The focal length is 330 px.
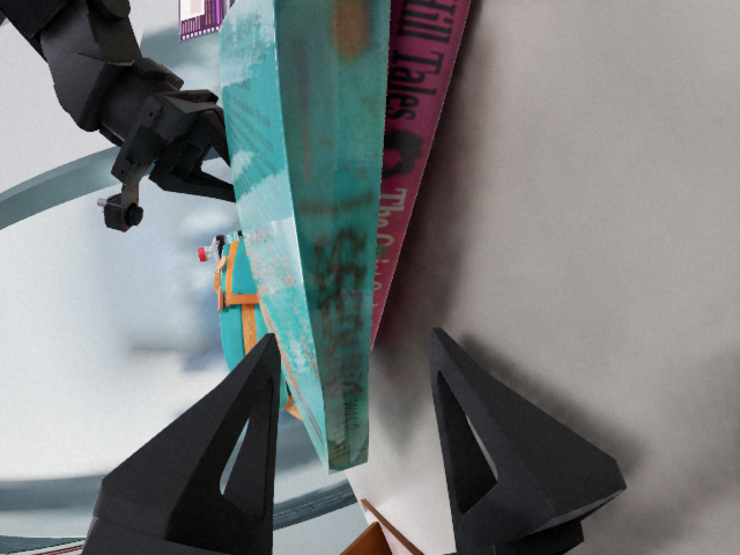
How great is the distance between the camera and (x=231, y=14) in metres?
0.09

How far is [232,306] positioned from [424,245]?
366 millimetres

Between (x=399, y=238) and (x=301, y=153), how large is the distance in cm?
7.2

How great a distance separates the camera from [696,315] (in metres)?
0.04

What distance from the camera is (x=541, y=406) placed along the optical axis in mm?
86

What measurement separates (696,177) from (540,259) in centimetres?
4.6

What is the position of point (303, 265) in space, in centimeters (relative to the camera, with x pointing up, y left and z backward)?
(0.3, 1.7, -8.3)

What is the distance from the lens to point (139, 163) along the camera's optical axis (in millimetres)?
194

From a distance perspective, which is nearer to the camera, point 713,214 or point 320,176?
point 713,214

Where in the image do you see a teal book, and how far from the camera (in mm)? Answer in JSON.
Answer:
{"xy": [294, 165], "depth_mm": 68}

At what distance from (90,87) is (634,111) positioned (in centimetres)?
28.1

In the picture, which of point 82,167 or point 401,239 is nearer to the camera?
point 401,239

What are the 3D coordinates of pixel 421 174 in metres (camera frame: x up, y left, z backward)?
(0.036, -0.018, -0.111)

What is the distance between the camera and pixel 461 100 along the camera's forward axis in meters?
0.09

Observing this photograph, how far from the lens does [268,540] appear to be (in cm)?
7.7

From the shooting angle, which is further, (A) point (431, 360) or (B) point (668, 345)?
(A) point (431, 360)

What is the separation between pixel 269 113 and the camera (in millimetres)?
70

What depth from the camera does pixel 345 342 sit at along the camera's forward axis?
111 mm
